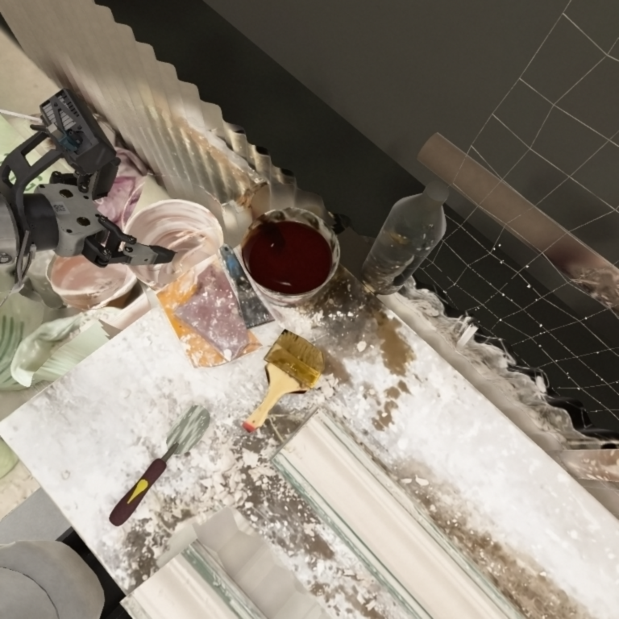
How far would I have to move to get from the scraper at (184,439) to the translucent grey bottle at (398,238) in a straight line? Round it. -> 47 cm
distance from the long white molding at (400,536) to the orange flat sheet at (201,355)? Round it. -> 44 cm
Work out how far the scraper at (184,439) is from the camera's viewpoint. Round it. -> 66 cm
the point at (391,279) or the translucent grey bottle at (398,238) nearer to camera -> The translucent grey bottle at (398,238)
Guess how far the point at (87,169) is from the lens. Round it. -> 36 cm
how far past the long white molding at (400,536) is the tub at (299,242), depth-wise
Round it. -> 14 cm
distance camera the orange flat sheet at (201,355)
Round it. -> 71 cm
